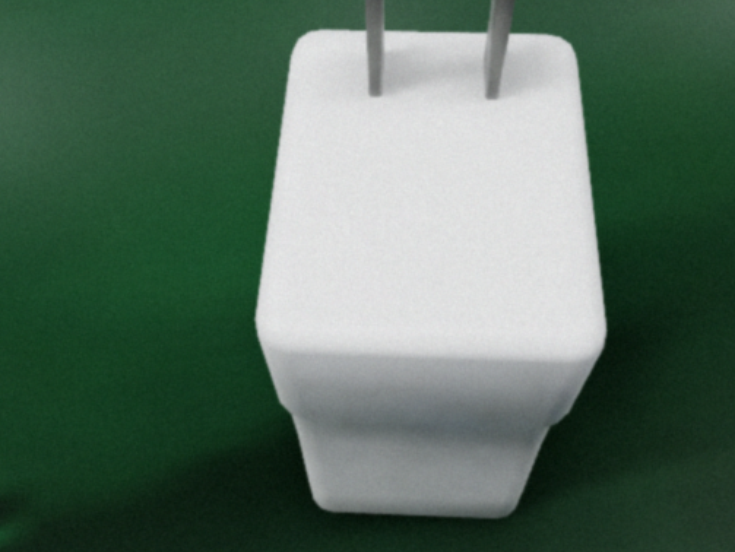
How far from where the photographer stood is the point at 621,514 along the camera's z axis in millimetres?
126

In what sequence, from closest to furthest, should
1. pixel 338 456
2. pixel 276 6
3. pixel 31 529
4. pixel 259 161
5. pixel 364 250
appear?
1. pixel 364 250
2. pixel 338 456
3. pixel 31 529
4. pixel 259 161
5. pixel 276 6

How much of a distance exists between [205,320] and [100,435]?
2.6 cm

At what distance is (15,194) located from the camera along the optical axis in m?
0.161

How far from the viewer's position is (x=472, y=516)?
0.124 metres

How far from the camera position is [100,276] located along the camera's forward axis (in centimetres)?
15.1

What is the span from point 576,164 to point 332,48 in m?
0.030

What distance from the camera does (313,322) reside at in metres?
0.073

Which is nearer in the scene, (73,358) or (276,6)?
(73,358)

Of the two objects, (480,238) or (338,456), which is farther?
(338,456)

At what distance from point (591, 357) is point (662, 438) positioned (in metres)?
0.069

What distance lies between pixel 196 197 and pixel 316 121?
0.079 meters

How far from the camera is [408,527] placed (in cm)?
12.6

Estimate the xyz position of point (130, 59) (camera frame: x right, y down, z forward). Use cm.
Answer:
(-5.2, -4.8, 17.8)

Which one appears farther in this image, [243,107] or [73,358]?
[243,107]

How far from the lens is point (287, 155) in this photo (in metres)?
0.083

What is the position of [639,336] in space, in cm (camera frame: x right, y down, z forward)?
(4.8, 1.1, 14.1)

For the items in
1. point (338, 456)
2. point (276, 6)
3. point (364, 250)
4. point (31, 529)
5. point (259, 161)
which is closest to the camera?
point (364, 250)

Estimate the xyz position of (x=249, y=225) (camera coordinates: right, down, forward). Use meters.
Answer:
(-0.023, -0.010, 0.155)

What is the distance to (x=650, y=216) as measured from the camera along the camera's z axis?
0.505 feet

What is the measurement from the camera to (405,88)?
87 millimetres

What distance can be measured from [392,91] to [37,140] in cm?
10.8
